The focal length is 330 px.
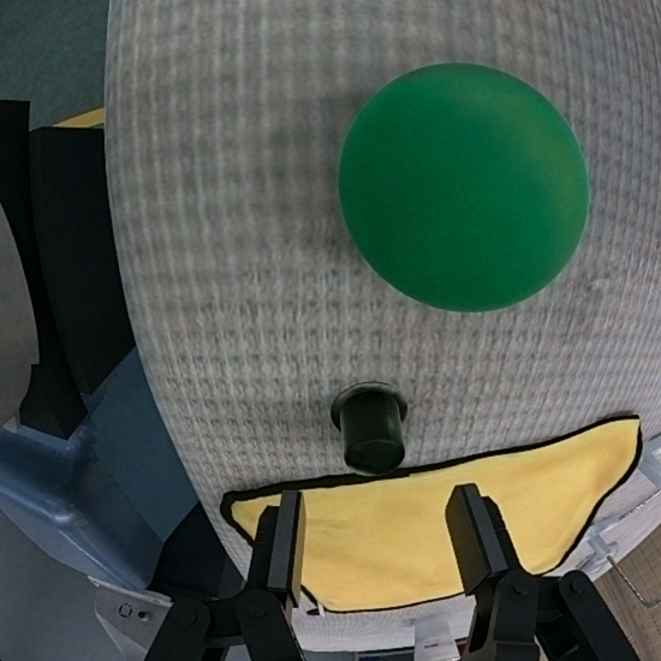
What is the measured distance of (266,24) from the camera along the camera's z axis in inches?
2.82

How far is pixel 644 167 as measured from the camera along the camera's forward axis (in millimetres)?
84

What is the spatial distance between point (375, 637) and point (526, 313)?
27.29 inches

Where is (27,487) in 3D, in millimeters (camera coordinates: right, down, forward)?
(-296, 154, 194)

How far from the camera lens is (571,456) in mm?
157

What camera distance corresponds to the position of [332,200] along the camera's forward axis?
10.0cm

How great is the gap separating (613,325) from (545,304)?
0.053 metres

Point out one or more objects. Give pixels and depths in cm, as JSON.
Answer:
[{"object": "green ball", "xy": [494, 232], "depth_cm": 4.7}, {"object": "dark green cylinder", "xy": [368, 427], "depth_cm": 11.6}, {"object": "wire stand", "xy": [654, 472], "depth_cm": 14.3}]

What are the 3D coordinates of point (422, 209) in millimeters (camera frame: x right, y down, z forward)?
(15, -20, 50)

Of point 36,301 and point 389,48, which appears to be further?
point 36,301

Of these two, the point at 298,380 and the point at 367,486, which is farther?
the point at 367,486

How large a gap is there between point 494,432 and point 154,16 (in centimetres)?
23.8

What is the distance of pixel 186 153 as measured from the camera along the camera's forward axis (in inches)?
3.62

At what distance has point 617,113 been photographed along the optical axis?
0.075 metres

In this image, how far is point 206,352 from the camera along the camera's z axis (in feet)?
0.415

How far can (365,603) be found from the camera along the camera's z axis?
0.919 feet

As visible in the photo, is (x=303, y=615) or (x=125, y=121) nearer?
(x=125, y=121)

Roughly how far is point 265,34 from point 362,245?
0.083 m
